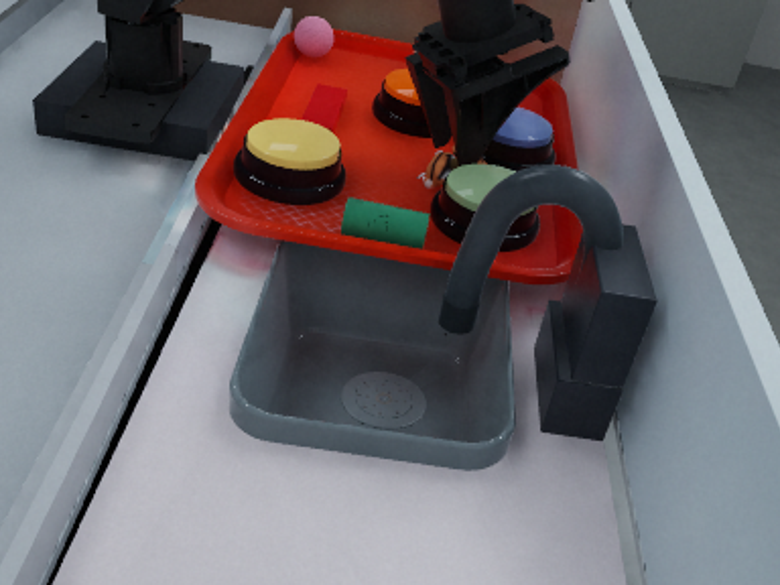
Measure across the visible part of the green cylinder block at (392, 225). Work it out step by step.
Physical span ≈ 5.9 cm
Edge pixels: (343, 215), (426, 232)
Apparent span = √((426 - 343)² + (232 - 215)²) = 85 px
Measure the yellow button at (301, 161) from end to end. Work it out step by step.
Physical span ≈ 8.2 cm
Edge pixels: (233, 161), (341, 161)
Apparent span = 341 - 233 = 108 px
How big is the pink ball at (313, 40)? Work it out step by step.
Physical span ≈ 3.9 cm
Edge pixels: (313, 16), (313, 56)
Apparent span = 56 - 16 = 40 px
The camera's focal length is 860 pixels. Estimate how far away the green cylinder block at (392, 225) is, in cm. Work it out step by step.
Distance = focal length × physical span / apparent span = 860 × 5.9 / 85 = 59.7 cm
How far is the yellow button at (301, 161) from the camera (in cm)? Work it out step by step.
Distance = focal length × physical span / apparent span = 860 × 8.2 / 108 = 65.3 cm
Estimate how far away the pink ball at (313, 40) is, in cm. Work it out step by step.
Distance = focal length × physical span / apparent span = 860 × 3.9 / 40 = 83.8 cm
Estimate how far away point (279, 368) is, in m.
0.617
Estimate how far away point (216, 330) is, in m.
0.559
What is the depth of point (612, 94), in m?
0.704
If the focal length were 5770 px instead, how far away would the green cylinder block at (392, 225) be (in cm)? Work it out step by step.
Distance = focal length × physical span / apparent span = 5770 × 5.9 / 85 = 400.5 cm
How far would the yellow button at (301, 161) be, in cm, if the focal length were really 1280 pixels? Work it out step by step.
Distance = focal length × physical span / apparent span = 1280 × 8.2 / 108 = 97.2 cm
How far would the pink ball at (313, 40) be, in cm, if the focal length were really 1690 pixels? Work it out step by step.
Distance = focal length × physical span / apparent span = 1690 × 3.9 / 40 = 164.8 cm
